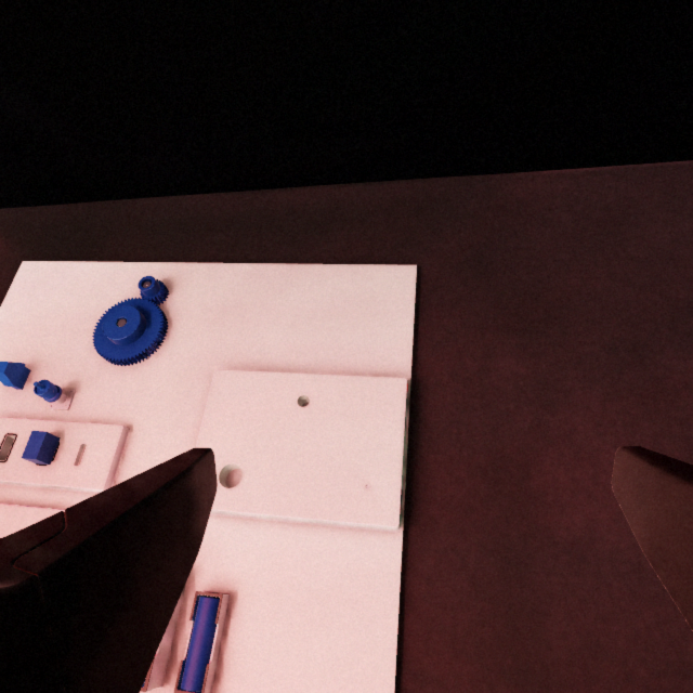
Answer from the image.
Is the small blue block @ (x=18, y=371) located more distant from the camera compared to the thin blue rod @ (x=192, y=678)? Return a boolean.
Answer: true
Could you estimate how far the surface at (x=171, y=659) is from the camera, in centimeters? Answer in a sentence.
Answer: From where the picture was taken, the surface at (x=171, y=659) is about 31.4cm away.
Say the depth of the surface at (x=481, y=571). [centimeters] Answer in a sentence.
Answer: The photo places the surface at (x=481, y=571) at a depth of 32.1cm.
Let me know the depth of the surface at (x=431, y=552). [centimeters] Answer in a sentence.
Answer: Measured from the camera, the surface at (x=431, y=552) is 33.0cm away.
